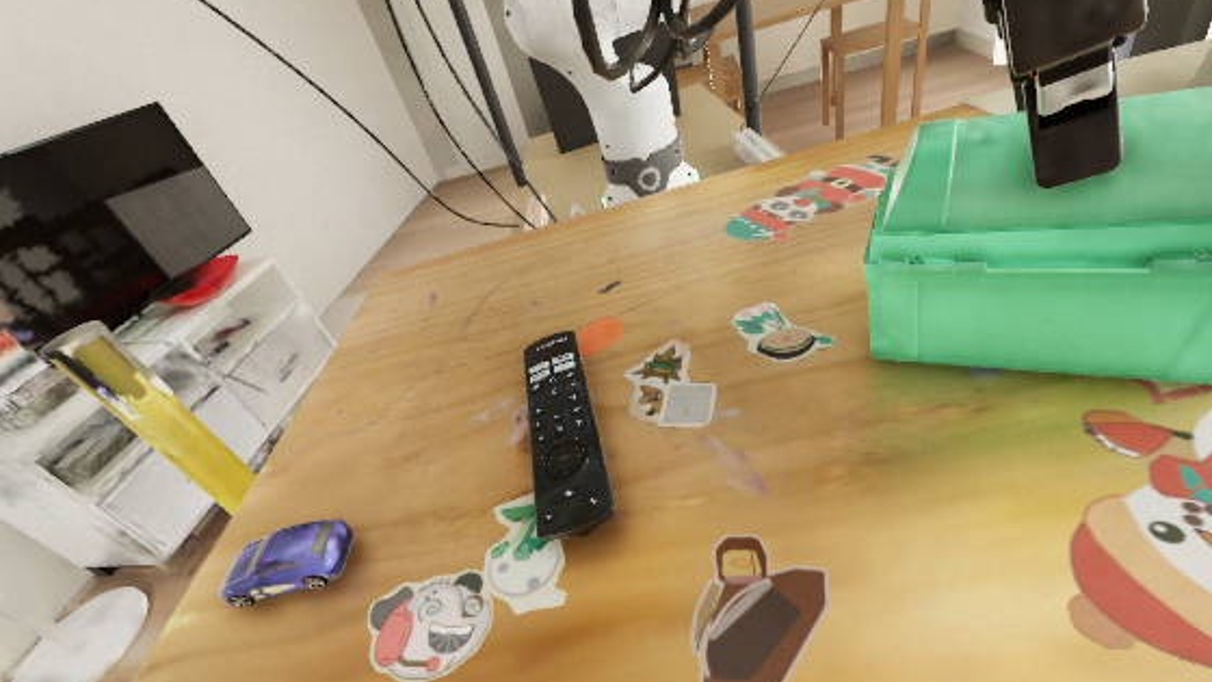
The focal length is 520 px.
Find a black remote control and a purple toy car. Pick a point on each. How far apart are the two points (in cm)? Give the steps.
Black remote control: at (574, 434), depth ≈ 27.4 cm
Purple toy car: at (295, 553), depth ≈ 25.8 cm
Offset in the image plane ≈ 14.8 cm
Depth offset = 27.4 − 25.8 = 1.6 cm
Straight-line distance = √(offset in the image plane² + depth offset²) = √(14.8² + 1.6²) = 14.9 cm
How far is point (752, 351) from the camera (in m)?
0.307
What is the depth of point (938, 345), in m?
0.254
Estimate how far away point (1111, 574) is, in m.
0.173
